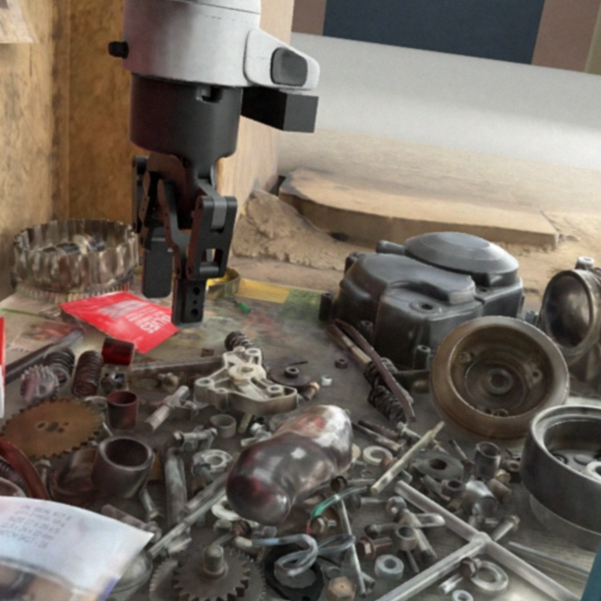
- What's the distance from my viewpoint to the double gear at pixel (224, 586)? [m]
- Approximately 0.393 meters
- From the camera's point of view, how much farther is the small red packet at pixel (147, 326) than the point at (273, 408)? [m]
- Approximately 0.152 meters
- Straight-line distance, the double gear at pixel (224, 586) to the small red packet at pixel (147, 326)? [m]
- Approximately 0.352 meters
